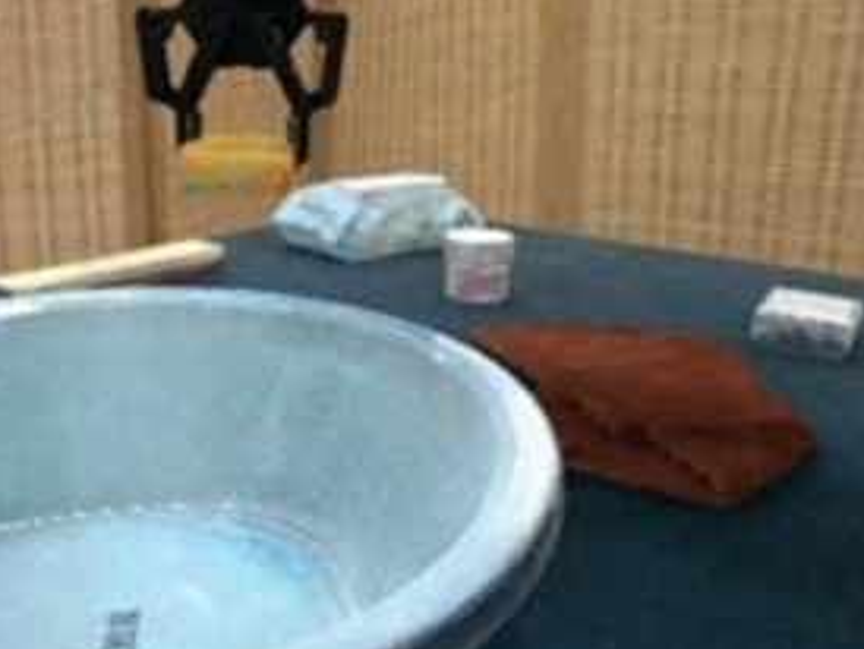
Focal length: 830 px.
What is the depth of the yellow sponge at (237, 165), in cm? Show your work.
Real size ≈ 6.9 cm
Edge pixels: (179, 165), (292, 165)
Apparent size = 292 - 179 = 113 px
Depth = focal length * real size / apparent size = 830 * 6.9 / 113 = 50.7 cm
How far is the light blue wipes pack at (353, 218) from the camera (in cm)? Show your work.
Real size ≈ 18.7 cm
Edge pixels: (281, 230), (463, 201)
Apparent size = sqrt((463 - 281)^2 + (230 - 201)^2) = 184 px
Depth = focal length * real size / apparent size = 830 * 18.7 / 184 = 84.4 cm
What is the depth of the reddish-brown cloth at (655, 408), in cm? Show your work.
Real size ≈ 14.3 cm
Edge pixels: (527, 376), (809, 447)
Apparent size = sqrt((809 - 527)^2 + (447 - 376)^2) = 291 px
Depth = focal length * real size / apparent size = 830 * 14.3 / 291 = 40.8 cm
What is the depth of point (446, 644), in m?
0.153
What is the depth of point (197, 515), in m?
0.339
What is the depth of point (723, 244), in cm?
114.5
